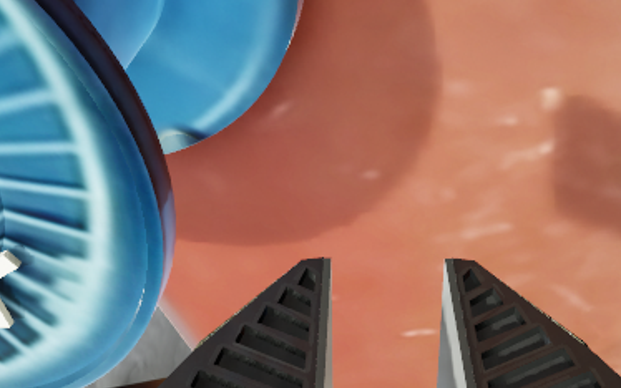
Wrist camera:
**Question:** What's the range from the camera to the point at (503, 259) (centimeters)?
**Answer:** about 27.0 cm

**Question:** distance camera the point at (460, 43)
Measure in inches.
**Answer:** about 8.9 in

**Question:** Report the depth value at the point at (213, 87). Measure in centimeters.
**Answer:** about 23.8 cm

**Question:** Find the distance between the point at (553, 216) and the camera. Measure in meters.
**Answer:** about 0.256 m

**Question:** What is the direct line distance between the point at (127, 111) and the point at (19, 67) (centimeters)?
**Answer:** about 1.7 cm

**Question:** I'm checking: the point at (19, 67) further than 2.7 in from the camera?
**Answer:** yes

